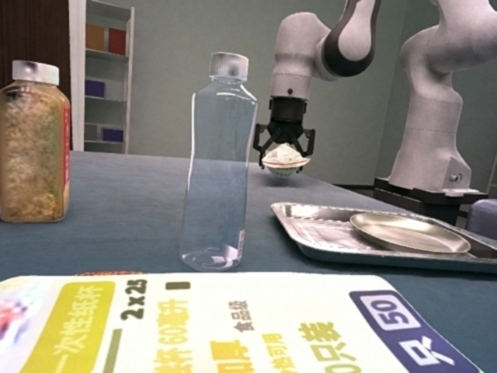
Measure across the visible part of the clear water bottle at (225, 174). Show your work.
Actual size ~ 4.9 cm
Endpoints: (188, 172), (247, 176)
Size in pixels = sqrt((247 - 188)**2 + (176 - 172)**2) = 59 px
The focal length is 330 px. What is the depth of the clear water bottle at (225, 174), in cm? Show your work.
Distance = focal length * actual size / size in pixels = 330 * 4.9 / 59 = 27.4 cm
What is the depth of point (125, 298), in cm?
12.2
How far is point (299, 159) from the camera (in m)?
0.702
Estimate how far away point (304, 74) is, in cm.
69.2
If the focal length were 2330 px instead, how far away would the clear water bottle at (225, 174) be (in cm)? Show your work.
Distance = focal length * actual size / size in pixels = 2330 * 4.9 / 59 = 193.5 cm
